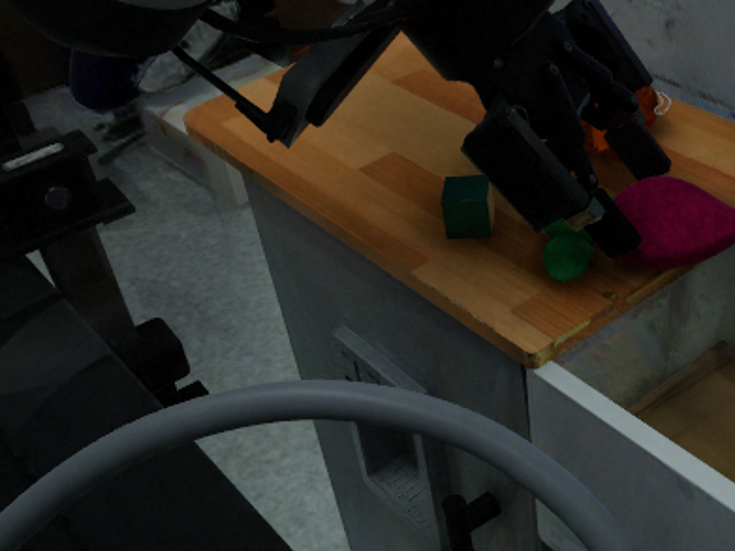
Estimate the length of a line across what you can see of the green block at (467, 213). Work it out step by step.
Actual span ≈ 3.7 cm
Edge pixels: (467, 175), (467, 238)
Span in pixels = 238 - 175 = 63 px
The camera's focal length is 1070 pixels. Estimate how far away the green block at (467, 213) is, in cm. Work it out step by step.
Distance = focal length × actual span / span in pixels = 1070 × 3.7 / 63 = 62.8 cm
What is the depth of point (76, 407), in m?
0.297
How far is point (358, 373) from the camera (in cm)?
74.7
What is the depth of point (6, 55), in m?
2.111
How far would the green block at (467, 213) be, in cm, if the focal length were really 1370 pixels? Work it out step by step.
Distance = focal length × actual span / span in pixels = 1370 × 3.7 / 63 = 80.5 cm
